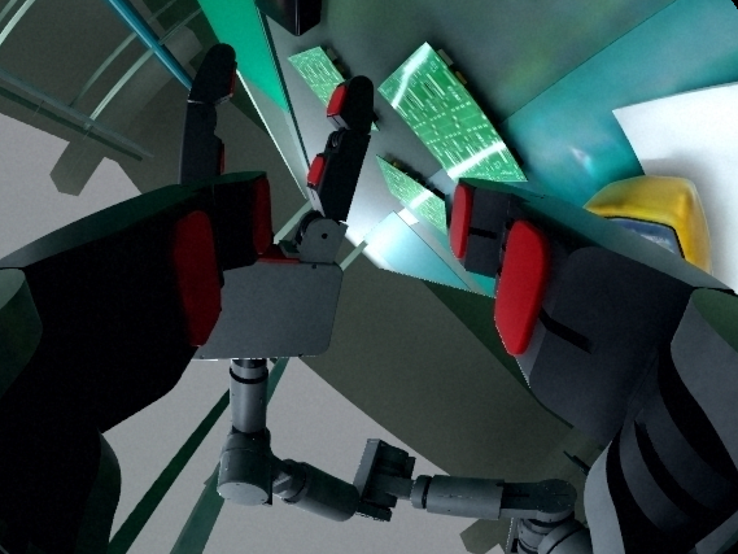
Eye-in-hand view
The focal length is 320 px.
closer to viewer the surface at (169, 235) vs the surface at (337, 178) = surface at (169, 235)
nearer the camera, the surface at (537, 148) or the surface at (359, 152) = surface at (537, 148)
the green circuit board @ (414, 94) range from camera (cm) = 27.1
